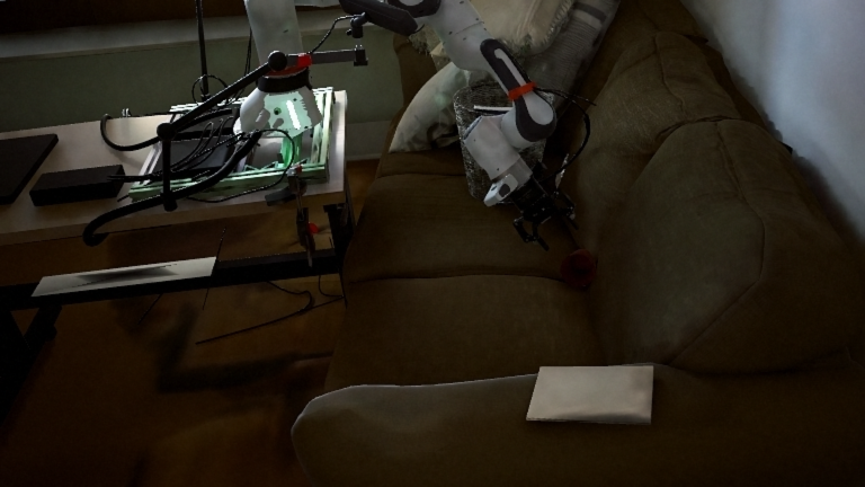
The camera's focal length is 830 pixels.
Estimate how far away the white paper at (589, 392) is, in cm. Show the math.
Physical span: about 17.8 cm
Edges: (534, 391), (651, 395)
Span in the image = sqrt((651 - 534)^2 + (395 - 391)^2) = 117 px
Distance = focal length * physical span / span in the image = 830 * 17.8 / 117 = 126.3 cm
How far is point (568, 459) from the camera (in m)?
1.25
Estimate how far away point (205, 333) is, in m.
2.72
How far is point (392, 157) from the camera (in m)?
2.60
